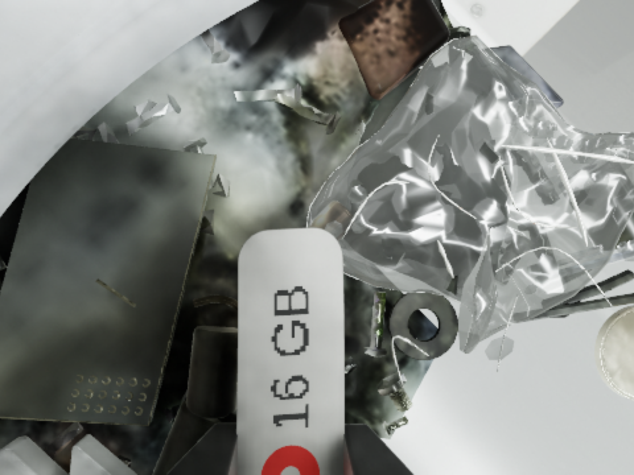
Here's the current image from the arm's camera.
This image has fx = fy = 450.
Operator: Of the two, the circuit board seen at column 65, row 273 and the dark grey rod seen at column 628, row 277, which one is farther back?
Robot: the dark grey rod
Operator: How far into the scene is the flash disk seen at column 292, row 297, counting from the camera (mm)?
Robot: 70 mm
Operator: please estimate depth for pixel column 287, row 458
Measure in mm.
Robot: 68 mm
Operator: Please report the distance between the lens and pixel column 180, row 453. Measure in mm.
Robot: 81 mm
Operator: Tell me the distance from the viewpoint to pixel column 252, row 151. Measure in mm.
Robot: 89 mm
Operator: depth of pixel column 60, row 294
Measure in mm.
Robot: 79 mm
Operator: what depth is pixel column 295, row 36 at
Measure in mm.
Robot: 91 mm
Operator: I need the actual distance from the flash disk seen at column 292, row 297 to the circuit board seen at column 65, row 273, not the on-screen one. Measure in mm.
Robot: 43 mm
